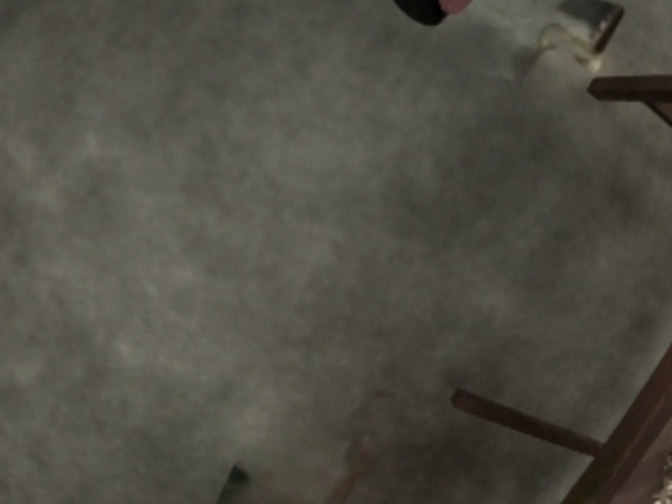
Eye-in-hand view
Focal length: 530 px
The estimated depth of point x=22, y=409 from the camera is one hundred thirty-five centimetres.
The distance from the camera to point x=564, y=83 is one hundred twenty-three centimetres.
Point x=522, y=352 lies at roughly one hundred forty-two centimetres from the camera.
